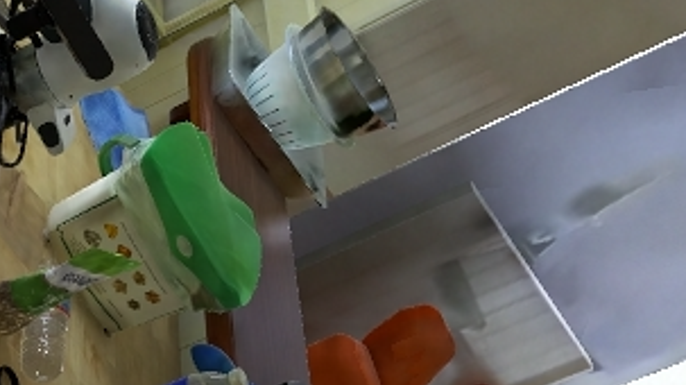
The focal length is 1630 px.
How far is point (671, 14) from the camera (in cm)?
295.2
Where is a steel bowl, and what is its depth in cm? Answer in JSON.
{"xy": [329, 87], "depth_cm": 274.9}
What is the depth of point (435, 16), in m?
2.938
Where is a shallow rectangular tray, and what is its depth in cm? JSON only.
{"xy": [238, 37], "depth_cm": 295.5}
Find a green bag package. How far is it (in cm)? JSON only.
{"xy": [64, 281], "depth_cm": 198.1}
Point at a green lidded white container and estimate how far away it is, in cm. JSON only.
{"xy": [168, 184], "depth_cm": 224.6}
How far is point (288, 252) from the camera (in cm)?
280.1
